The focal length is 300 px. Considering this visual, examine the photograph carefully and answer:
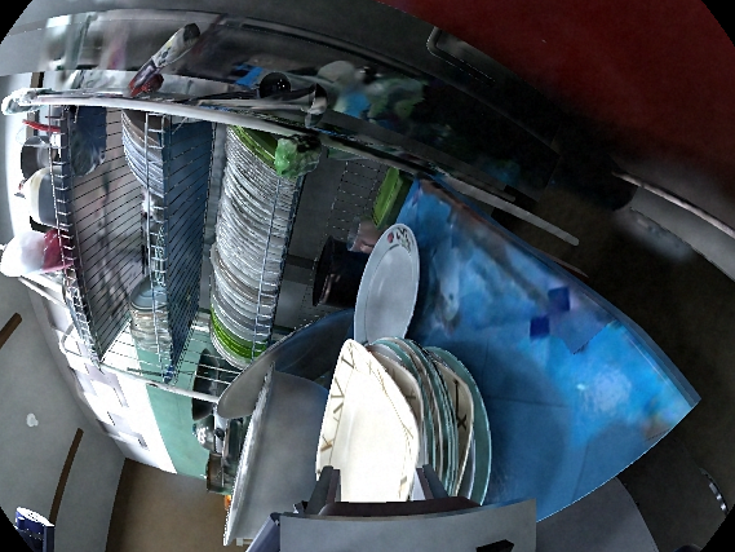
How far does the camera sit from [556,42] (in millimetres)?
205

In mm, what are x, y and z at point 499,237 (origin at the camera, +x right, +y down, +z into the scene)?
(129, -38, 271)

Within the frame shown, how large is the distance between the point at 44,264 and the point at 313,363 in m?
0.81

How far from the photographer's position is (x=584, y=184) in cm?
66.4

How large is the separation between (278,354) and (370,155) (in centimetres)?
49.0

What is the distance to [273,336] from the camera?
1107mm

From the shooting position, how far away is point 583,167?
67.0 centimetres

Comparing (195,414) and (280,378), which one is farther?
(195,414)

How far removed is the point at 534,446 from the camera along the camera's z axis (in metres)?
0.17

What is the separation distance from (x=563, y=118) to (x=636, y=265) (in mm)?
563

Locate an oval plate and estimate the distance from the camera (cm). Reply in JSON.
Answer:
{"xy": [389, 290], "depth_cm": 49.3}

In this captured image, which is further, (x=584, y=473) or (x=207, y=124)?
(x=207, y=124)

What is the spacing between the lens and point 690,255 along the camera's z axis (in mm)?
353

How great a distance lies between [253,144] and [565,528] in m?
0.77

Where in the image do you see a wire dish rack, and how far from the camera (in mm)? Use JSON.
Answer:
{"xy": [114, 210], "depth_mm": 607}

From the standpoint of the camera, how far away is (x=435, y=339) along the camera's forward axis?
338 mm

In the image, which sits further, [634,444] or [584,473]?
[584,473]

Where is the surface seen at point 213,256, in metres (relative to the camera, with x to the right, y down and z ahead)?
(-0.404, -0.051, 0.713)

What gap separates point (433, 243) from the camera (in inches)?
15.57
